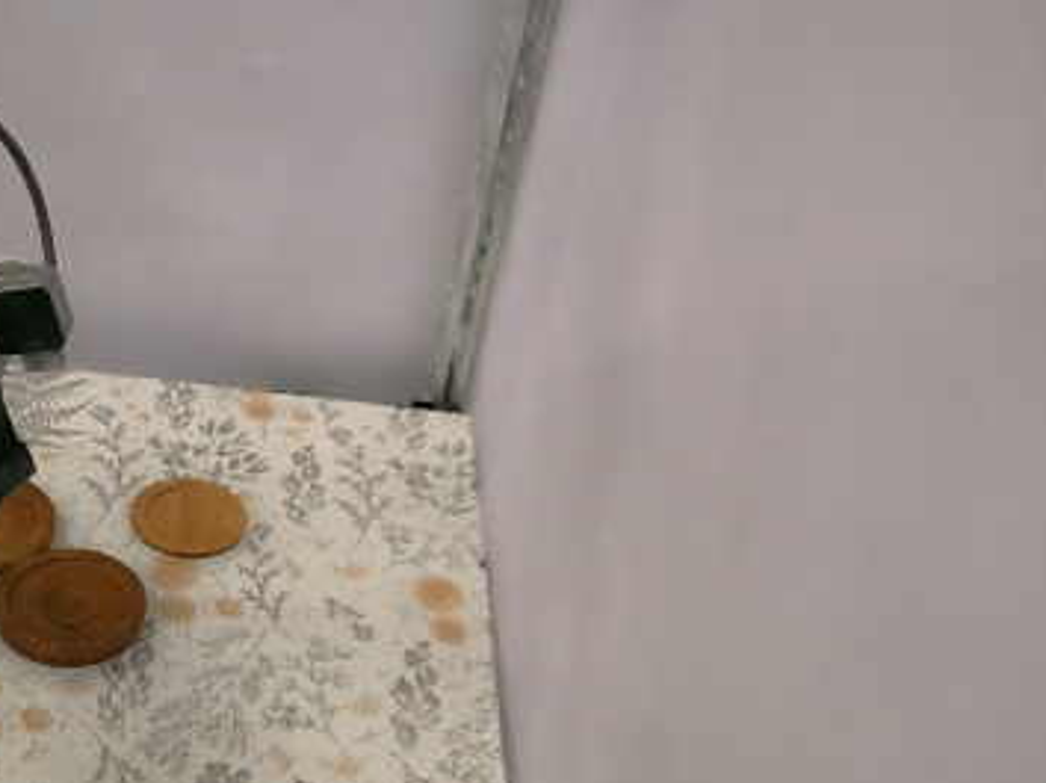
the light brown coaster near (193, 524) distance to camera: 1.12 meters
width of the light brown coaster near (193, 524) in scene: 0.09 meters
